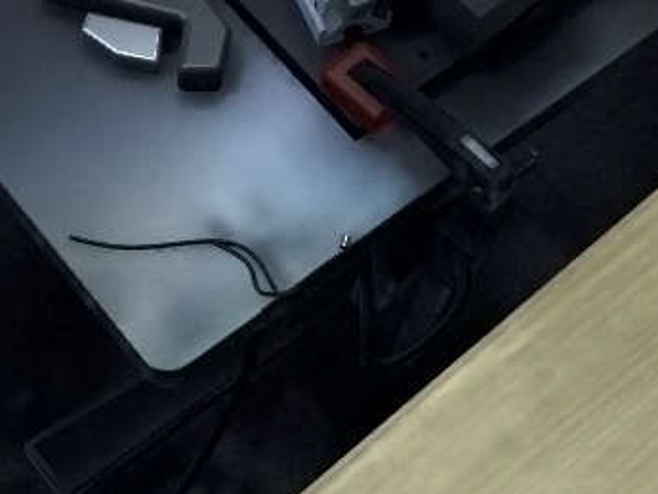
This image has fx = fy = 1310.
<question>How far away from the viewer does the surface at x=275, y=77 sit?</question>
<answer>about 25.4 inches</answer>
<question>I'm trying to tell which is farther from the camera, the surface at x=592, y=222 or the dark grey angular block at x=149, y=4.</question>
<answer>the surface at x=592, y=222</answer>
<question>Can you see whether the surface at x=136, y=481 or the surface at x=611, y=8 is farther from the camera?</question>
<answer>the surface at x=136, y=481</answer>
